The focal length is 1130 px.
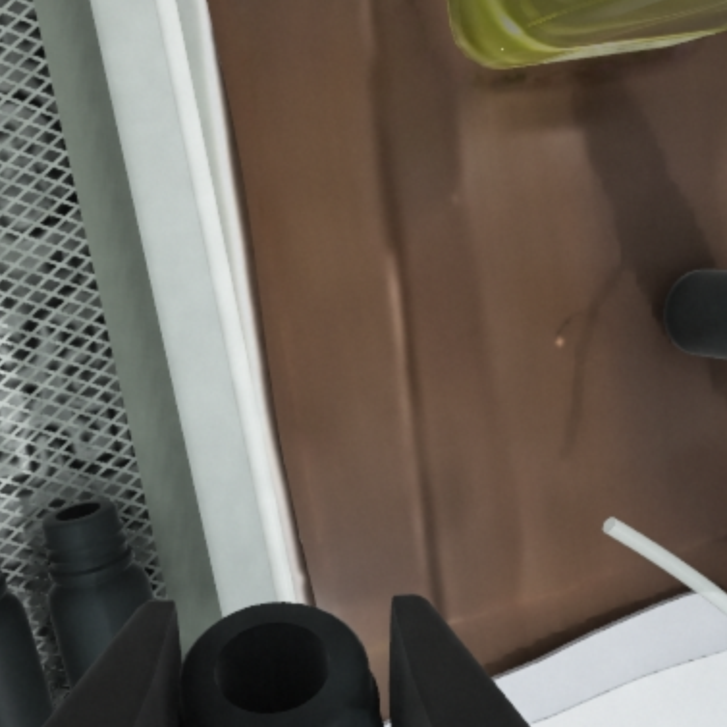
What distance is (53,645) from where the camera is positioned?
26.7 cm

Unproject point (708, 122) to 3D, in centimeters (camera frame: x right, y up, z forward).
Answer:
(9.4, 6.6, 31.7)

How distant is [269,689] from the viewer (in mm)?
109

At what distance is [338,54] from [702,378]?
0.448ft

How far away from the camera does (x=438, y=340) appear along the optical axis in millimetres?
295

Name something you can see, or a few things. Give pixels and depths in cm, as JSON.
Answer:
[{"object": "white mesh tray", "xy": [116, 99], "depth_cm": 23.6}]

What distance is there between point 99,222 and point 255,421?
114mm

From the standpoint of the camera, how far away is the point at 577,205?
0.30 metres

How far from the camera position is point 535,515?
0.31 meters

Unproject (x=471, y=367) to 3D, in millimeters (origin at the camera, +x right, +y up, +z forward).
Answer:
(28, -1, 299)

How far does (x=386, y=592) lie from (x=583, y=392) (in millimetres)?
76

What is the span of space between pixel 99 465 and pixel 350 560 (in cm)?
7.0

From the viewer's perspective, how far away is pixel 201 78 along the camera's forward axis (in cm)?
26.6

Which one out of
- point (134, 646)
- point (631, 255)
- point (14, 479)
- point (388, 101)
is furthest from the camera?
point (631, 255)

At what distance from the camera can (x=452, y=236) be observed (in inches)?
11.57

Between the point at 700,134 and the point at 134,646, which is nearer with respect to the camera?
the point at 134,646

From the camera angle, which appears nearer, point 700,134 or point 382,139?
point 382,139

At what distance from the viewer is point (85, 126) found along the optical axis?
9.79 inches
